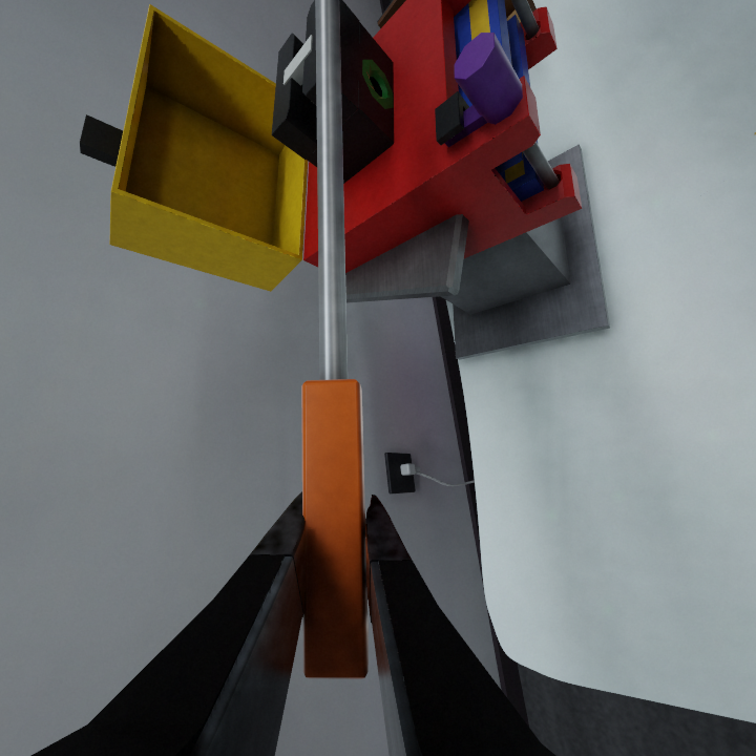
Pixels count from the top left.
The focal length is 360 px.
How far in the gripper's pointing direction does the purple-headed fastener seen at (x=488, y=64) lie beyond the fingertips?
Approximately 9.2 cm.
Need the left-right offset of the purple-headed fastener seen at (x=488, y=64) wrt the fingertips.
Right by 5.1 cm.
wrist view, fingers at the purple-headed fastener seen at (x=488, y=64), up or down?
Up.
